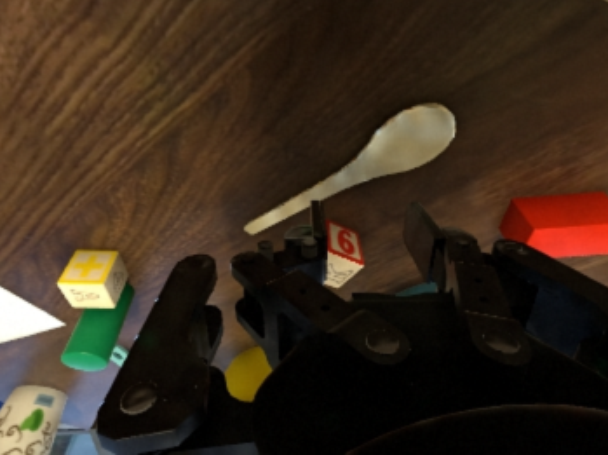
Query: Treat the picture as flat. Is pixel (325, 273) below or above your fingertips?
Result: Below.
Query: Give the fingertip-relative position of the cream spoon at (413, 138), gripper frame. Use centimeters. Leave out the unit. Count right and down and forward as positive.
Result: [+3.2, -3.5, +2.9]
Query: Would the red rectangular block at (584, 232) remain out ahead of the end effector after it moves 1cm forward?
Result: Yes.
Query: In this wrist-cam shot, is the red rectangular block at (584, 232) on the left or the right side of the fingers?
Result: right
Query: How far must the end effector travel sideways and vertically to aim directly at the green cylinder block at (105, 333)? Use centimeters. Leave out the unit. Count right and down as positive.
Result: [-16.8, +10.2]
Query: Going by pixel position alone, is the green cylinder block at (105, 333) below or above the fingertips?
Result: Below.
